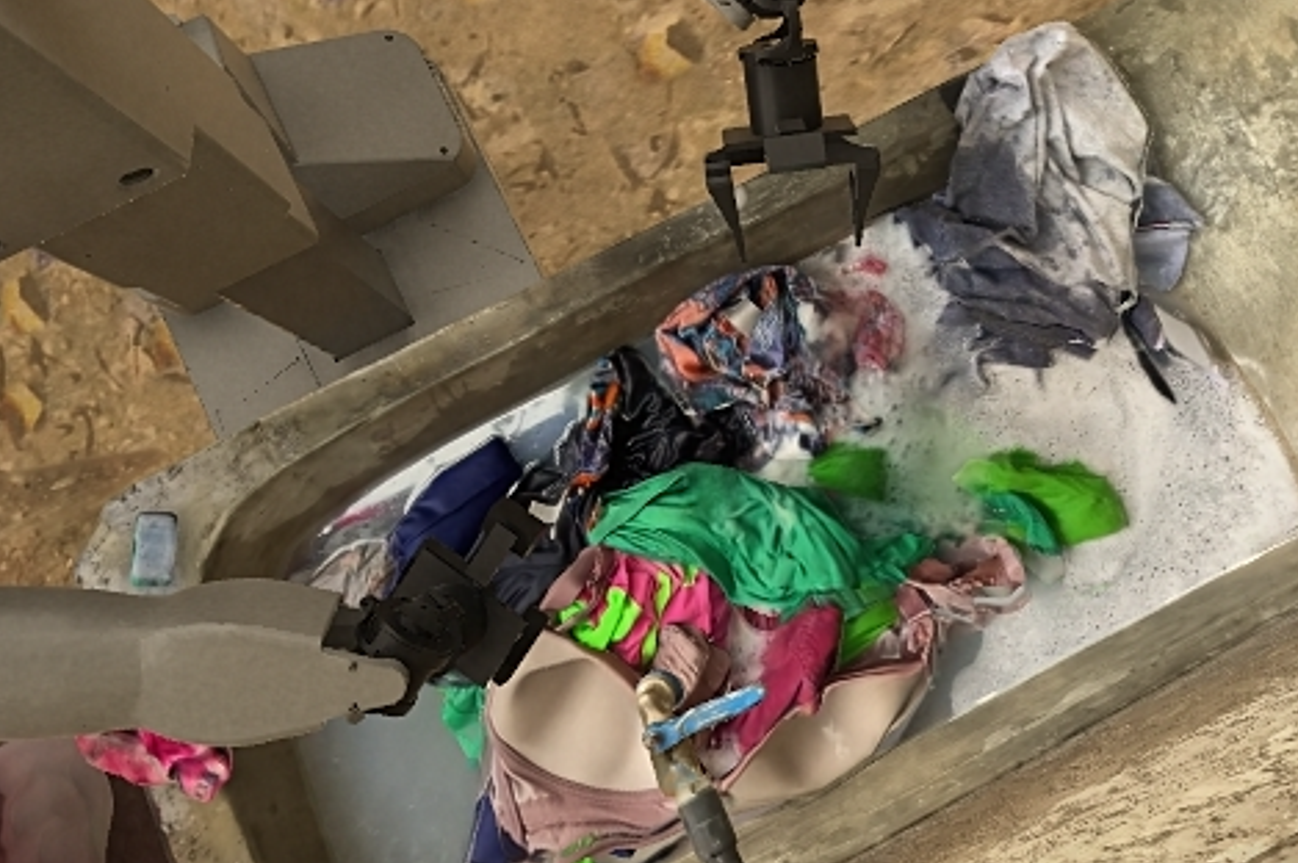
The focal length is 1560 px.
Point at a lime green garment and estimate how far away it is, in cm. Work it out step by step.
Position in the image: (1091, 535)
Edges: (1006, 464), (1122, 574)
Apparent size = sqrt((1122 - 1006)^2 + (574 - 464)^2) = 160 px
Physical size ≈ 13.8 cm
Distance from the camera = focal length * physical size / apparent size = 1560 * 13.8 / 160 = 134.6 cm
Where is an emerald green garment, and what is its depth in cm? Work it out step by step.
Position in the image: (781, 557)
Edges: (622, 490), (882, 598)
Apparent size = sqrt((882 - 622)^2 + (598 - 490)^2) = 282 px
Physical size ≈ 24.4 cm
Distance from the camera = focal length * physical size / apparent size = 1560 * 24.4 / 282 = 135.0 cm
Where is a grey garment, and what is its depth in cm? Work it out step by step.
Position in the image: (1094, 134)
Edges: (965, 88), (1163, 342)
Apparent size = sqrt((1163 - 965)^2 + (342 - 88)^2) = 322 px
Physical size ≈ 29.3 cm
Distance from the camera = focal length * physical size / apparent size = 1560 * 29.3 / 322 = 142.0 cm
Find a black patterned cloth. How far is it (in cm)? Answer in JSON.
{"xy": [640, 416], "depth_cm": 139.6}
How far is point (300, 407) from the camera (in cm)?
133.0
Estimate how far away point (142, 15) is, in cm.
128.5
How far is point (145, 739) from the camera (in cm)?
125.2
